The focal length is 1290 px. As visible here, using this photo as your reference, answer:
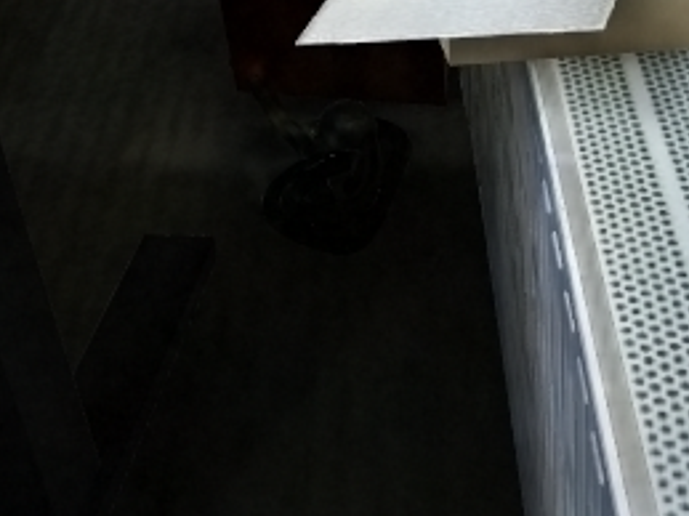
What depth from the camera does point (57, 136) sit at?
5.074 feet

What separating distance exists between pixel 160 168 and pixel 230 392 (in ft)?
1.25

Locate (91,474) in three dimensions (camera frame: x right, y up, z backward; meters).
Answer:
(-0.183, -0.158, -0.981)

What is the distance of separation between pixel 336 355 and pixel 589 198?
0.77 meters

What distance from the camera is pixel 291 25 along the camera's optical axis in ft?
4.94

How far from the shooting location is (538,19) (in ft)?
1.53

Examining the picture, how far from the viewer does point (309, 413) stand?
3.746 feet

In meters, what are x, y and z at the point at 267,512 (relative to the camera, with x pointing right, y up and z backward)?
(-0.060, -0.203, -1.061)

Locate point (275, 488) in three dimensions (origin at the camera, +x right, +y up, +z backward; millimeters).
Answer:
(-55, -187, -1080)

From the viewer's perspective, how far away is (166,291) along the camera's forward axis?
3.775ft

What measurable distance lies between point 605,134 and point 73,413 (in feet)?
1.89

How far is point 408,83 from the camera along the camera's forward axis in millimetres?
1509

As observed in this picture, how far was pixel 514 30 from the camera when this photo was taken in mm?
465

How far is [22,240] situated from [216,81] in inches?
31.03

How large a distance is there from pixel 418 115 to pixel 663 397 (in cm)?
115.8

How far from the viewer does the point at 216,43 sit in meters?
1.69

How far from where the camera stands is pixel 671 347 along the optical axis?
378 millimetres
